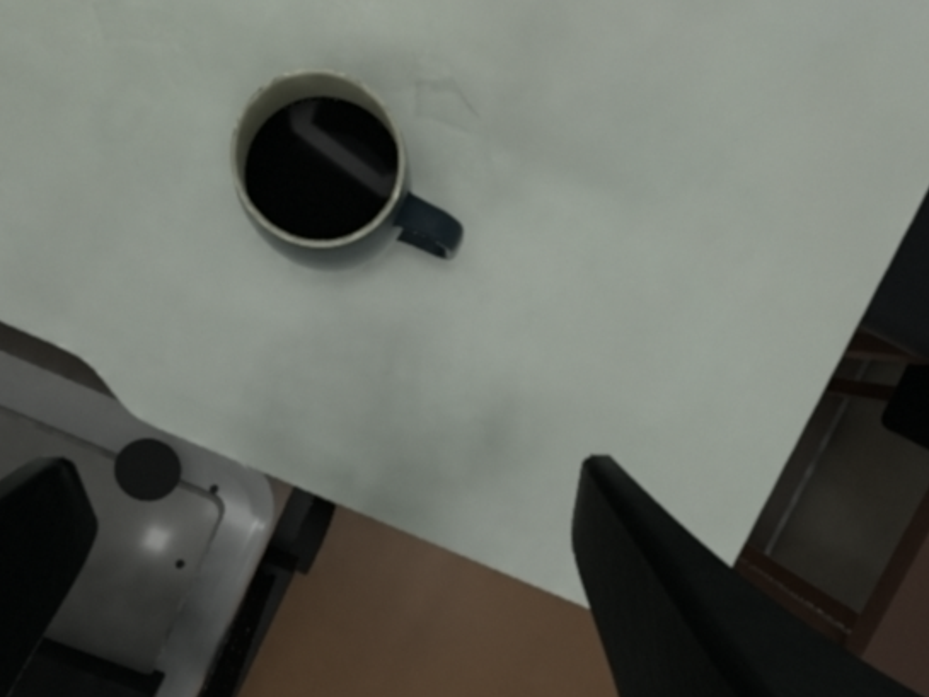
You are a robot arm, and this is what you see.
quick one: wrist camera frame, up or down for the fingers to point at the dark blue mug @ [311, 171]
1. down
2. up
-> 2.
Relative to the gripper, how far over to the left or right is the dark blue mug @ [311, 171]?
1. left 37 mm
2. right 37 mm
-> 1.
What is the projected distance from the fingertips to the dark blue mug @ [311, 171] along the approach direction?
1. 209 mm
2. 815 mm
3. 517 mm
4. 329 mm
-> 1.
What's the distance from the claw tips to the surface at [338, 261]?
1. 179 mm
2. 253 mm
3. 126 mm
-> 1.
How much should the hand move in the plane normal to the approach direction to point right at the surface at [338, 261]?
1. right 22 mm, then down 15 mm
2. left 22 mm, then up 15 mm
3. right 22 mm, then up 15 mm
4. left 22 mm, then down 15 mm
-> 4.
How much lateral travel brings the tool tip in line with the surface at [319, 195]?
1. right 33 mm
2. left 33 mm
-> 2.
